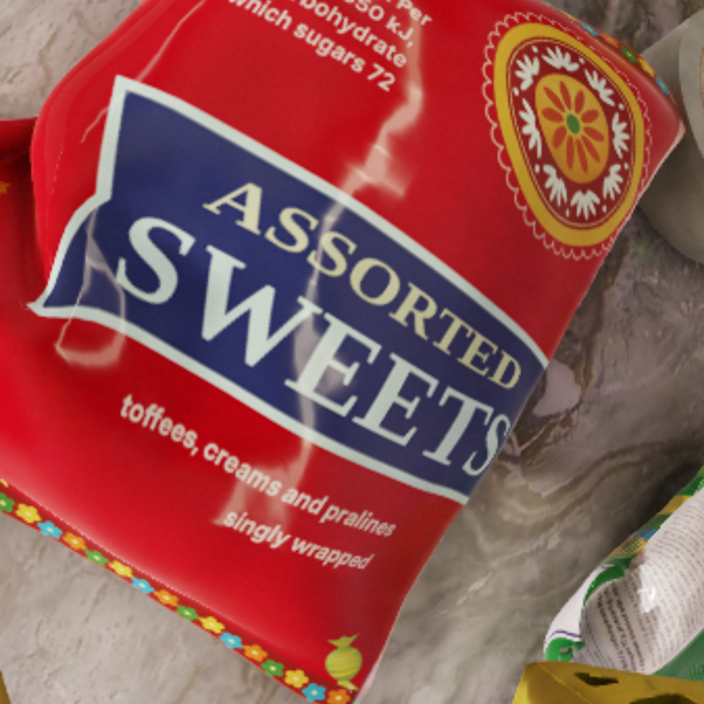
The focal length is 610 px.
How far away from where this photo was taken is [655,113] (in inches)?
6.63

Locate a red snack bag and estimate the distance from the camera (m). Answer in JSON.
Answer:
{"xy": [267, 448], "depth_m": 0.132}

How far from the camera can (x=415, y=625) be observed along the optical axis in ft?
0.689

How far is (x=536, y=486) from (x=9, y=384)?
18.1 centimetres

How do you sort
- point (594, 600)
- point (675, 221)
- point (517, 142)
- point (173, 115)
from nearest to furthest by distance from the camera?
point (173, 115) < point (517, 142) < point (594, 600) < point (675, 221)

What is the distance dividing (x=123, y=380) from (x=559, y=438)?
0.533ft

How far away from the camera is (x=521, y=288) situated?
152mm

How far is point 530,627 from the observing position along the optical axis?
0.716ft

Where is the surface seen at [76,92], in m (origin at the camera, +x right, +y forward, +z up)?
(-0.054, 0.110, 0.055)

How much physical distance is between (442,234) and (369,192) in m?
0.019

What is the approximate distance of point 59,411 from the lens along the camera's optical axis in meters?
0.116

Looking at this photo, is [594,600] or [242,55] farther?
[594,600]

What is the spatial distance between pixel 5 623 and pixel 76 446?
122 mm

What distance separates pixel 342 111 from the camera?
0.120 m

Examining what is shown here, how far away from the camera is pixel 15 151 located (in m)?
0.127

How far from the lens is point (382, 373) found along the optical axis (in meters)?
0.137

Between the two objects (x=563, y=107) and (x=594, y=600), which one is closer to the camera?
(x=563, y=107)

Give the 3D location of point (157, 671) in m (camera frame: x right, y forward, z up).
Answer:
(-0.068, 0.193, -0.117)
